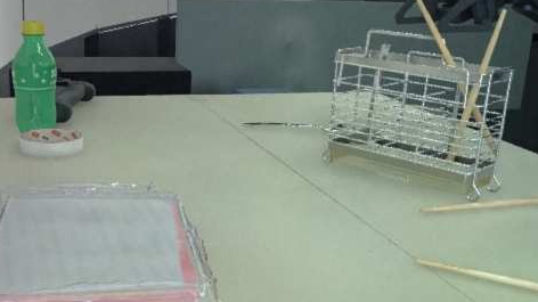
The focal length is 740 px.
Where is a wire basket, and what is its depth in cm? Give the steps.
Pixel: (373, 155)
Endpoints: (331, 104), (503, 125)
Apparent size = sqrt((503 - 331)^2 + (125 - 104)^2) = 173 px
True size: about 20.8 cm
Depth = focal length * true size / apparent size = 740 * 20.8 / 173 = 89.0 cm
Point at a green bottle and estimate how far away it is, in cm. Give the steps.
Pixel: (35, 90)
Endpoints: (13, 83), (55, 83)
Apparent size = 55 - 13 = 42 px
True size: about 5.8 cm
Depth = focal length * true size / apparent size = 740 * 5.8 / 42 = 102.2 cm
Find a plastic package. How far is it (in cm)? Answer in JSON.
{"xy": [6, 282], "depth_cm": 55.3}
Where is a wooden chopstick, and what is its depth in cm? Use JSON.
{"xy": [519, 202], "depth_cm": 85.4}
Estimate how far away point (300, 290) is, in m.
0.62
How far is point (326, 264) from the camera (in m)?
0.68
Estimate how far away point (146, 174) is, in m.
0.92
